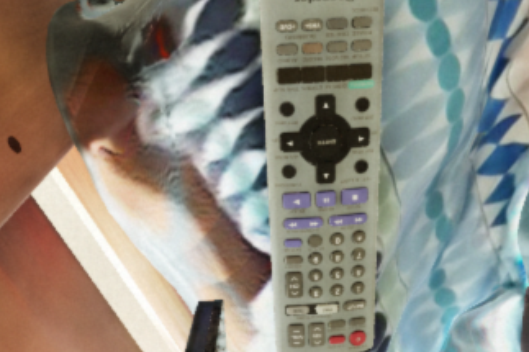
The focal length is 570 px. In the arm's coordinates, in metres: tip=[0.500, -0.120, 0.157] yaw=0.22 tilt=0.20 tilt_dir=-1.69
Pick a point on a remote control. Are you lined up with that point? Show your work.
Remote control: at (323, 279)
Going straight down, the gripper lands at: (340, 182)
Gap right in the picture: about -0.008 m
Gap up in the picture: about -0.048 m
Picture right, in the arm's axes = (cos(yaw), sin(yaw)) = (cos(0.22), sin(0.22)) = (0.976, 0.218)
Picture up, in the arm's axes = (-sin(yaw), cos(yaw)) = (-0.218, 0.976)
Move = gap right * picture right + gap up * picture up = -0.008 * (0.976, 0.218) + (-0.048) * (-0.218, 0.976) = (0.003, -0.049) m
Goal = tip + move = (0.500, -0.120) + (0.003, -0.049) = (0.503, -0.169) m
Length of the move = sqrt(0.003^2 + (-0.049)^2) = 0.049 m
Lined up (within 0.02 m)? 0.049 >= 0.02, so no
